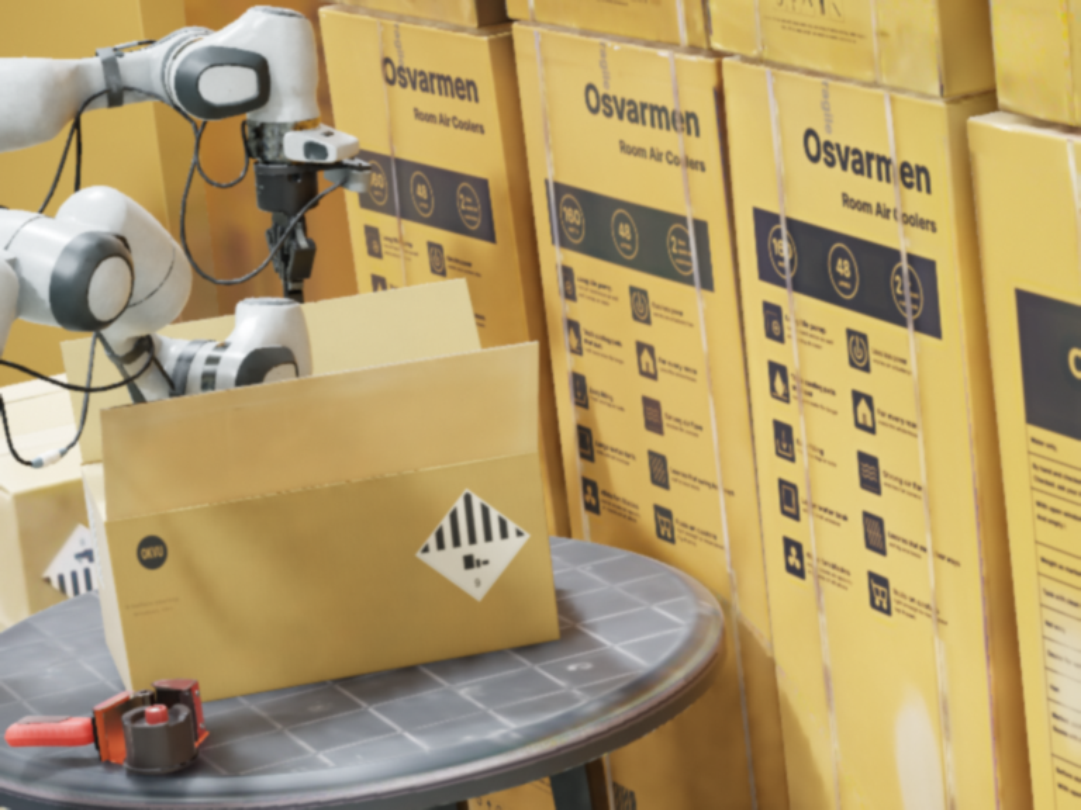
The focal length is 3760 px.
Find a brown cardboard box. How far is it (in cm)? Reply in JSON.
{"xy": [386, 533], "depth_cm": 424.0}
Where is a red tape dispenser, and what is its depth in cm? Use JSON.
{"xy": [131, 734], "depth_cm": 400.3}
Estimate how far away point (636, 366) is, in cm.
456.8
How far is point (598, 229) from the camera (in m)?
4.571
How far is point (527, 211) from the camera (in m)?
4.762
